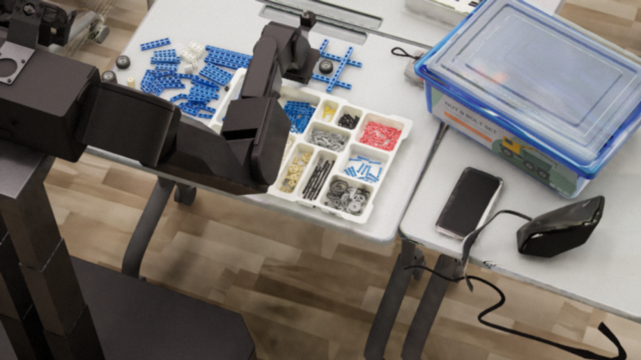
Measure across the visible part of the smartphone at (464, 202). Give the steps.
Physical size ≈ 8.5 cm
Edges: (450, 195), (489, 214)
Size in the image = √((489 - 450)² + (214 - 195)²) = 43 px
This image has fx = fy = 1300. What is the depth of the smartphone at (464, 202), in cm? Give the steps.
Distance from the camera = focal length × physical size / size in the image = 1300 × 8.5 / 43 = 257.0 cm
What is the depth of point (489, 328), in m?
3.082
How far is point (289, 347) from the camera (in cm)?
305.2
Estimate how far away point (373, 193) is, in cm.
250.6
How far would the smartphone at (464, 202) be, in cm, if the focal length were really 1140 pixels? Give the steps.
Distance from the camera = focal length × physical size / size in the image = 1140 × 8.5 / 43 = 225.3 cm
